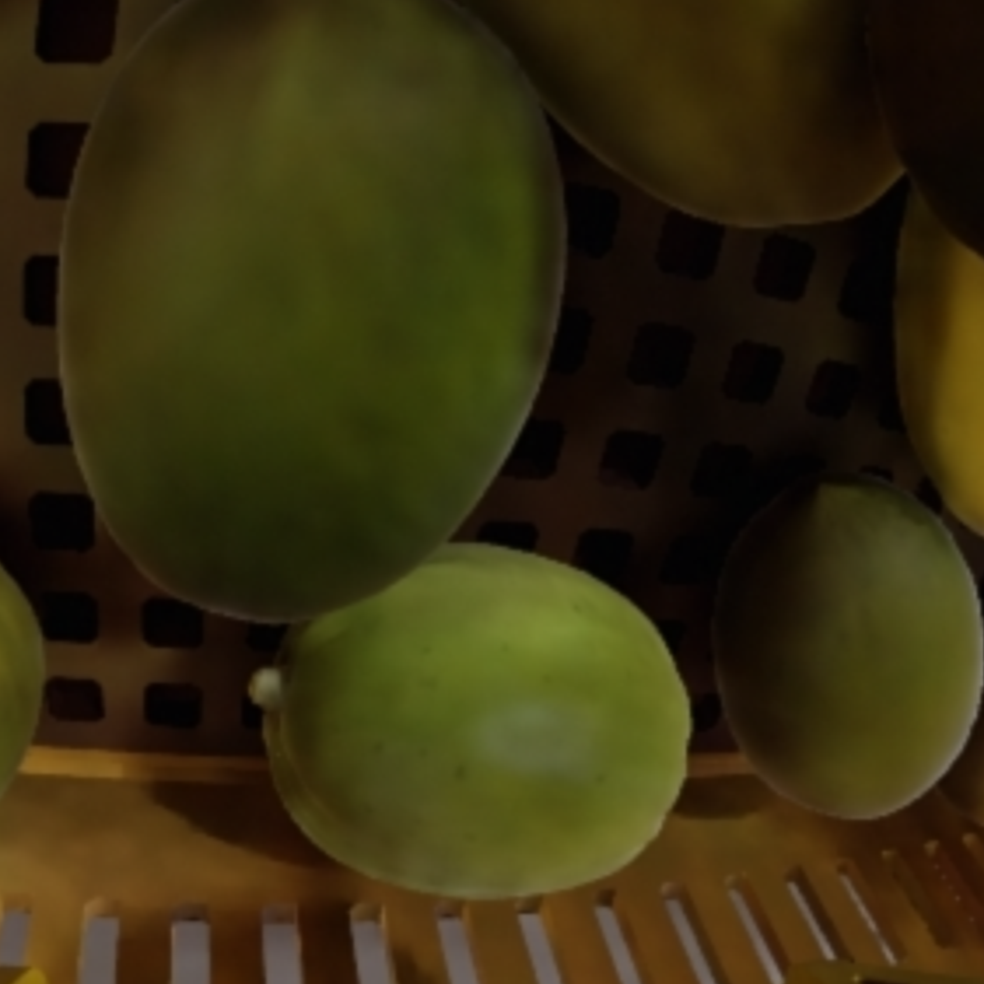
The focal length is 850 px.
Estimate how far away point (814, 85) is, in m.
0.07
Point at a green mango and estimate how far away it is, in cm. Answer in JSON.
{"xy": [470, 782], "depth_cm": 10.4}
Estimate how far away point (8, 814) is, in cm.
14.7
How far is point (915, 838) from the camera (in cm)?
17.6
